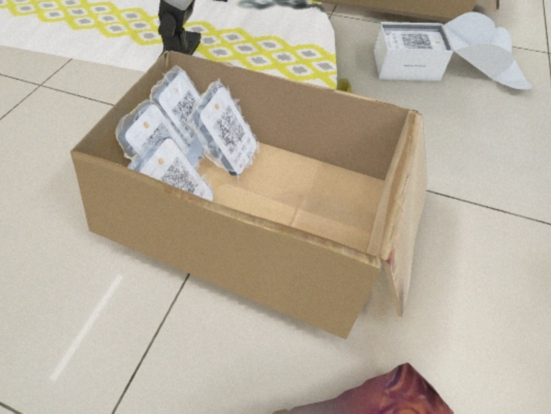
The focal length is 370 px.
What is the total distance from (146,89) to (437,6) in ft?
2.837

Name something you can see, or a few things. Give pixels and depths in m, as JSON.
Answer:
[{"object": "white cardboard box", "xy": [495, 53], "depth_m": 0.884}, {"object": "brown carton", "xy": [343, 157], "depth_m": 0.727}]

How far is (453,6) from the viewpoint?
1.046 m

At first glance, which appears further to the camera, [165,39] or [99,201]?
[165,39]

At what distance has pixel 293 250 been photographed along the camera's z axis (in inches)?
18.66

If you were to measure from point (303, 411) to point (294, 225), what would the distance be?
30.0cm

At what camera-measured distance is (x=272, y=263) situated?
500mm

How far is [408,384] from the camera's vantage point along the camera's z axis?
0.480 meters

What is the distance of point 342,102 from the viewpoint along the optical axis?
2.092ft

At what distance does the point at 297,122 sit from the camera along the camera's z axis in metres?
0.707

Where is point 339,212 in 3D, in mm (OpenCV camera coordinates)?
(117, 10, 683)

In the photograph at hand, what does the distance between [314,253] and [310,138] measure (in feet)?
1.057

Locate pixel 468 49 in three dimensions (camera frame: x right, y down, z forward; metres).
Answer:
(0.451, -0.368, 0.885)

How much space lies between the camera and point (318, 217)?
67.6cm

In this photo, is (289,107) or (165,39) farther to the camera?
(165,39)

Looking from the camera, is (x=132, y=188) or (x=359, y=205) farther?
(x=359, y=205)

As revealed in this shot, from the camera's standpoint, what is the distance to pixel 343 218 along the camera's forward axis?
67.6cm

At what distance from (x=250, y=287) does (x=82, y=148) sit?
1.083 ft
